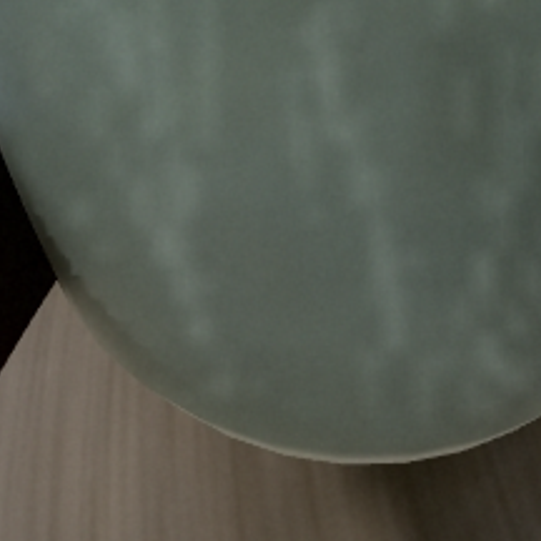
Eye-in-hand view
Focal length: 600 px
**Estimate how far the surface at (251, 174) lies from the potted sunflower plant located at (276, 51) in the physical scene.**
8 mm

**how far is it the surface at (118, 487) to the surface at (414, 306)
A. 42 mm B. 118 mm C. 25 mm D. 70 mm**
B. 118 mm

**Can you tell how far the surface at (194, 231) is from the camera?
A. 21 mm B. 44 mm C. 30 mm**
B. 44 mm

